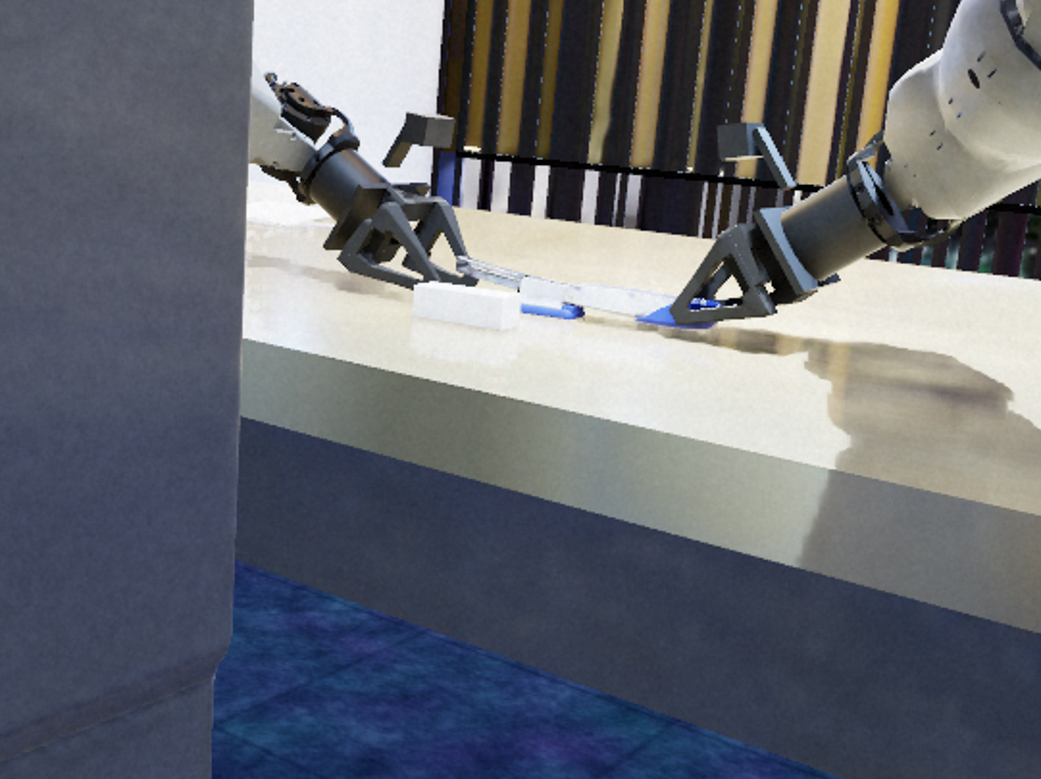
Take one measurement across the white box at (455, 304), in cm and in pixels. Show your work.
Physical size ≈ 8.0 cm
Edge pixels: (413, 298), (519, 313)
Size in the image = √((519 − 413)² + (313 − 298)²) = 107 px
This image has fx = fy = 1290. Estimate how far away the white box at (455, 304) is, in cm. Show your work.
Distance = focal length × physical size ÷ size in the image = 1290 × 8.0 ÷ 107 = 96.4 cm
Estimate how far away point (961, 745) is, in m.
1.18
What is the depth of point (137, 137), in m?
0.45
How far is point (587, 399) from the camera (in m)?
0.73
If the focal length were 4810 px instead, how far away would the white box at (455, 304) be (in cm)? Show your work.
Distance = focal length × physical size ÷ size in the image = 4810 × 8.0 ÷ 107 = 359.6 cm
